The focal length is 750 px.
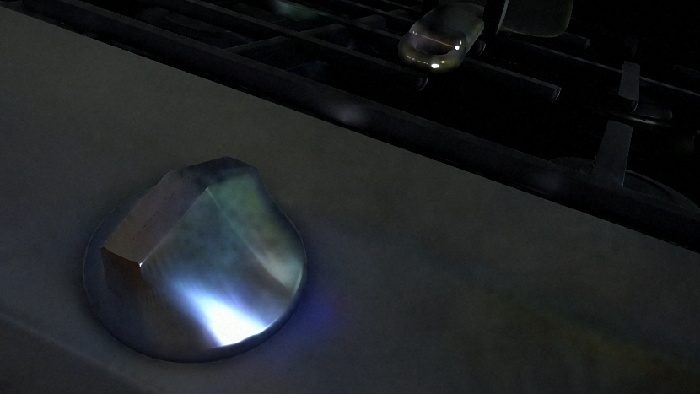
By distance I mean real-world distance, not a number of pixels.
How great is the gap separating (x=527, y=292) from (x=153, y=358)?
81mm

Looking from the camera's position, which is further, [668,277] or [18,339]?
[668,277]

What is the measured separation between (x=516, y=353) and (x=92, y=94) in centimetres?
13.3

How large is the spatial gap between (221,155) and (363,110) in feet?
0.175

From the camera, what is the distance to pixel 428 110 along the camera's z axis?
1.369ft

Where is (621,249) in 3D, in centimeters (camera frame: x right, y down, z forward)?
(6.7, 1.3, 18.8)

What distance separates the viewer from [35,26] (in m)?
0.236

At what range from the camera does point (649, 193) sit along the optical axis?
0.319m

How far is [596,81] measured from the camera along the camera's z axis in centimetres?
61.6

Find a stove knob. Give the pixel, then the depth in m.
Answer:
(205,257), 0.141 m

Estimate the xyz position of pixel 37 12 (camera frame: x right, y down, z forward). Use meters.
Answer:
(-0.110, -0.065, 0.258)

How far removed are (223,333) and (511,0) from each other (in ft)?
1.338

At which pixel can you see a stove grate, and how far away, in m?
(395, 14), 0.416 m

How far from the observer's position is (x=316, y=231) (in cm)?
17.3

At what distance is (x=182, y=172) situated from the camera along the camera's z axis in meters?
0.145

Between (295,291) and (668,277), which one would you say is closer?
(295,291)

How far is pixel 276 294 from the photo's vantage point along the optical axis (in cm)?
15.2

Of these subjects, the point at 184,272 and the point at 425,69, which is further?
the point at 425,69

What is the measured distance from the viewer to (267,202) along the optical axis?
0.533 ft
